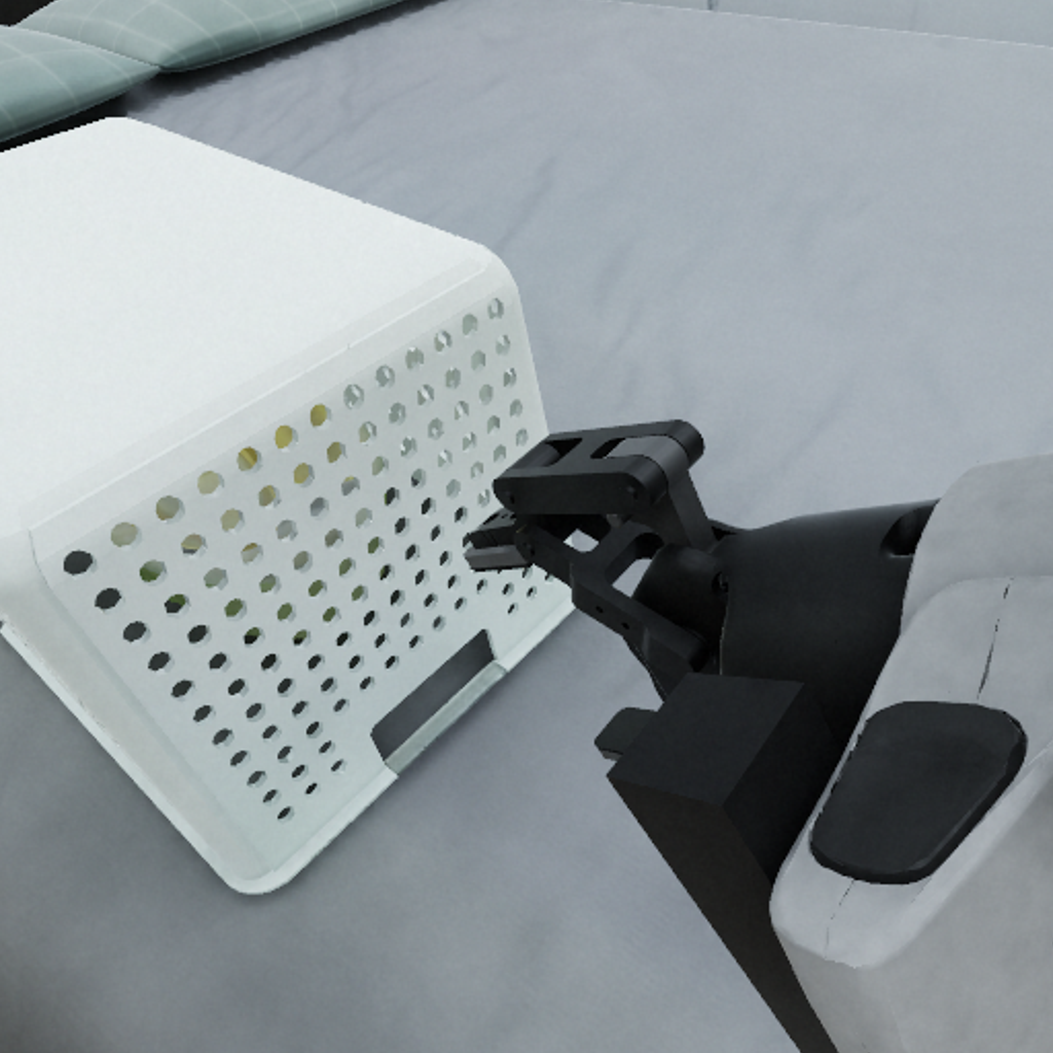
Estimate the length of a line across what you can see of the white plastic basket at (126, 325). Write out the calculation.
Actual size ≈ 20.8 cm
Edge pixels: (0, 630), (443, 230)
Size in the image = √((443 − 0)² + (630 − 230)²) = 597 px
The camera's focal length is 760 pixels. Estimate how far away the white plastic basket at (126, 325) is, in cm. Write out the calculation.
Distance from the camera = focal length × actual size / size in the image = 760 × 20.8 / 597 = 26.5 cm
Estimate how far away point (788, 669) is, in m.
0.158
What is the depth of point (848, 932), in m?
0.095
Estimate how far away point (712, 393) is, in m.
0.586
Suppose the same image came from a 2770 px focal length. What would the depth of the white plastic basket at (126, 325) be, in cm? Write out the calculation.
Distance from the camera = focal length × actual size / size in the image = 2770 × 20.8 / 597 = 96.5 cm
